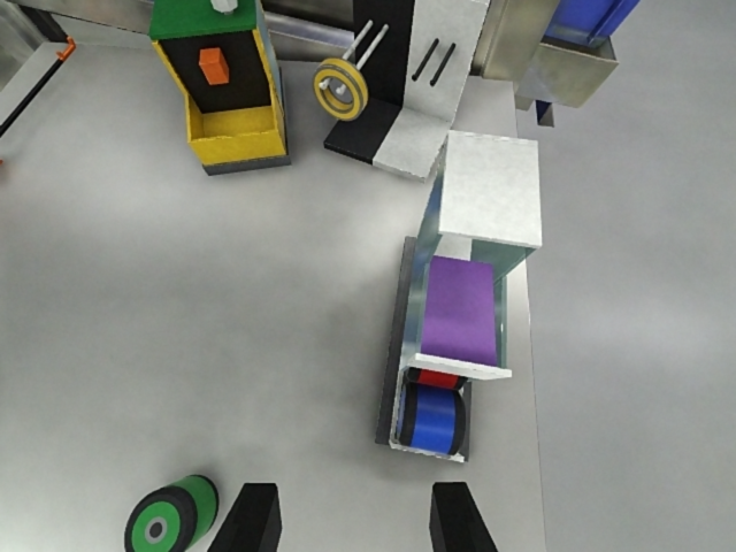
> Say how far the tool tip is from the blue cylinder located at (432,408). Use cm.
8.0
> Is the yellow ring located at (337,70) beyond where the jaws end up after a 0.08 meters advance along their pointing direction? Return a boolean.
true
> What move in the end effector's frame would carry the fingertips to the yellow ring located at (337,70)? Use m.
0.019 left / 0.191 up / 0.179 forward
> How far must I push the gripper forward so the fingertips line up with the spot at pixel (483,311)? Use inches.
2.9
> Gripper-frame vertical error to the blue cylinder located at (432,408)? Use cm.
1.7 down
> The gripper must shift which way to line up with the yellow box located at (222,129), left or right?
left
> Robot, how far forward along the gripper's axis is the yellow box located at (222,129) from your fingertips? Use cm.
24.5
